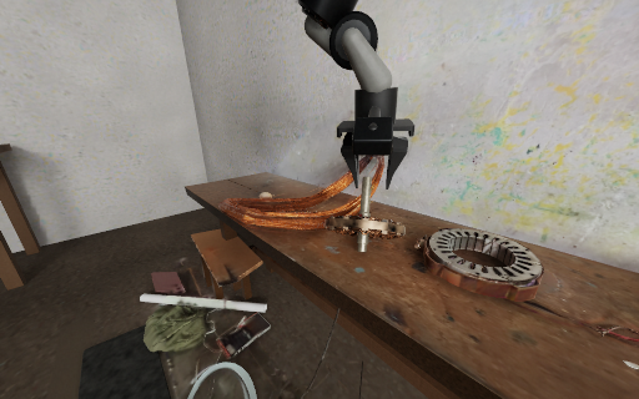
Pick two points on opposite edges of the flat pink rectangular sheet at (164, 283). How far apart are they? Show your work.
Physical size ≈ 13.0 cm
Edges: (153, 283), (180, 283)
Size in the image = 180 - 153 = 27 px
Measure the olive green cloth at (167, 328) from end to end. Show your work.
Physical size ≈ 21.7 cm
Edges: (144, 328), (205, 328)
Size in the image = 205 - 144 = 61 px
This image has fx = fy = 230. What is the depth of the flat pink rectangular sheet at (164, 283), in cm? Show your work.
Distance from the camera = focal length · physical size / size in the image = 230 · 13.0 / 27 = 110.7 cm
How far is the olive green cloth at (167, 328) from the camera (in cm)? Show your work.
Distance from the camera = focal length · physical size / size in the image = 230 · 21.7 / 61 = 81.8 cm
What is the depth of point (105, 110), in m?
1.497
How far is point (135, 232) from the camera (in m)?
1.605
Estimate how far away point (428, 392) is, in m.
0.502
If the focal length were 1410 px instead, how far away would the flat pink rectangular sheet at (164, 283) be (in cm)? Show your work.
Distance from the camera = focal length · physical size / size in the image = 1410 · 13.0 / 27 = 678.9 cm
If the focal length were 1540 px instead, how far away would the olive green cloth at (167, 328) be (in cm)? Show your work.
Distance from the camera = focal length · physical size / size in the image = 1540 · 21.7 / 61 = 547.8 cm
